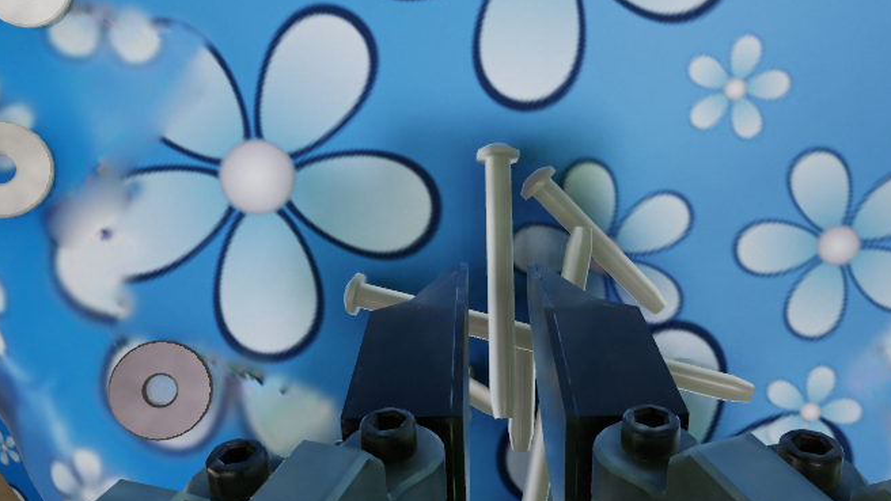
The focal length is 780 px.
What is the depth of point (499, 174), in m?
0.143
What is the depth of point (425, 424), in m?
0.079
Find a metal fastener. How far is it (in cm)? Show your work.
Location: (500, 160)
Edge pixels: (498, 142), (498, 418)
Span in pixels = 418 - 142 = 276 px
Physical span: about 5.0 cm
Distance = focal length * physical span / span in pixels = 780 * 5.0 / 276 = 14.1 cm
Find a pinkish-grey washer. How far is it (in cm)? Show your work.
Location: (160, 357)
Edge pixels: (123, 426), (197, 353)
Span in pixels = sqrt((197 - 123)^2 + (426 - 353)^2) = 104 px
Physical span: about 1.9 cm
Distance = focal length * physical span / span in pixels = 780 * 1.9 / 104 = 14.2 cm
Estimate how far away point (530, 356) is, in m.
0.148
